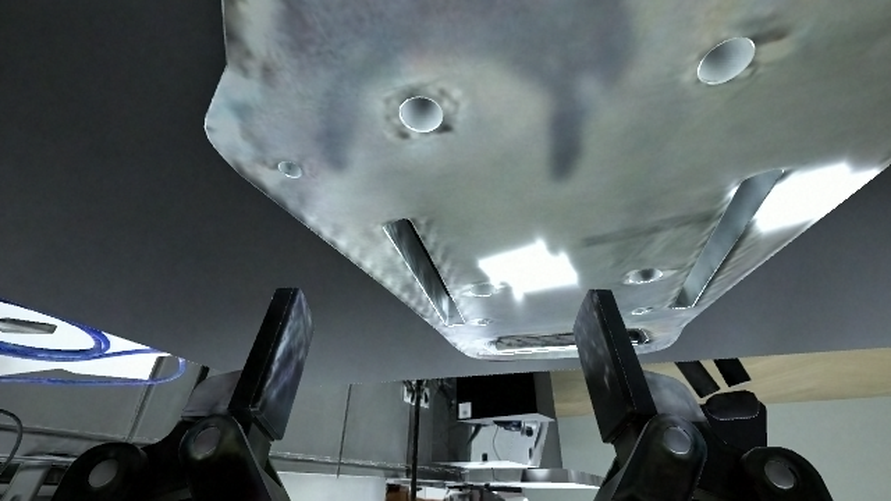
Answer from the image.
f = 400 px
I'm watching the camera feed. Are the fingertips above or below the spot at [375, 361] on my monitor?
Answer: In the shot, the fingertips are above the spot at [375, 361].
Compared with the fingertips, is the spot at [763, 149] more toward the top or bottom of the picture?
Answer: The spot at [763, 149] is nearer the top of the picture than the fingertips.
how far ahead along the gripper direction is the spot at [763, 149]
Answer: 0.7 cm more.
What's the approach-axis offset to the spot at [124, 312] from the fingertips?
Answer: 7.0 cm or so.
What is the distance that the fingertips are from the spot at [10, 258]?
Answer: About 23.6 cm.
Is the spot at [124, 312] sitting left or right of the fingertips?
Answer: Hmm, left.
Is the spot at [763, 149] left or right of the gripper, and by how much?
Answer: About 8.6 cm to the right.
